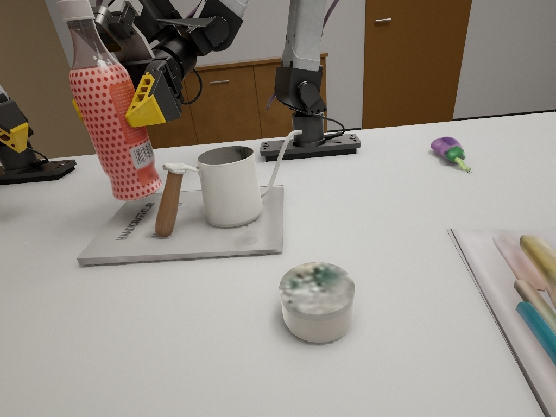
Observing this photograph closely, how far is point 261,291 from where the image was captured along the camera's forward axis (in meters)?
0.299

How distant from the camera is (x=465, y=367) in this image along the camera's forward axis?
214 mm

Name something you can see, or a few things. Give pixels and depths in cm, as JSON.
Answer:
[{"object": "purple eggplant toy", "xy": [454, 155], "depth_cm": 50.4}, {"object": "short round container", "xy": [320, 330], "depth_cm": 23.3}, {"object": "gooseneck pot", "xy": [223, 197], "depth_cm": 37.2}, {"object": "pink drink bottle", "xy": [98, 96], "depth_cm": 33.1}]

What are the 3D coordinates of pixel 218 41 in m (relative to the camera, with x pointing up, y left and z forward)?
(0.243, 0.087, 0.452)

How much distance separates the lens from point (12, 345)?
0.889ft

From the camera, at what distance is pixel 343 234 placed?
0.371 metres

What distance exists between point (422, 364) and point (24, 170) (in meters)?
0.788

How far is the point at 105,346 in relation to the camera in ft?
0.853

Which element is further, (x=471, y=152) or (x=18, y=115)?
(x=471, y=152)

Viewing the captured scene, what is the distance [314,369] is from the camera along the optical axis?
0.734ft

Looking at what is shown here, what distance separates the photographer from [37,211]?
52.0 centimetres

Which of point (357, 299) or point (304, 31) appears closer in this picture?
point (357, 299)

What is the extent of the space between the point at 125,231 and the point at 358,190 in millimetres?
332

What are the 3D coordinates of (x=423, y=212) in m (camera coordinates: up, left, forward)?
(-0.005, -0.186, 0.397)

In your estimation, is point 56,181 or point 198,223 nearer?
point 198,223

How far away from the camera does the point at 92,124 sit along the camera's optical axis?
34.6cm

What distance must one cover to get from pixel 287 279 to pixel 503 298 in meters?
0.181

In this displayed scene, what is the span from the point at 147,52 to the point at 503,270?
46.4 cm
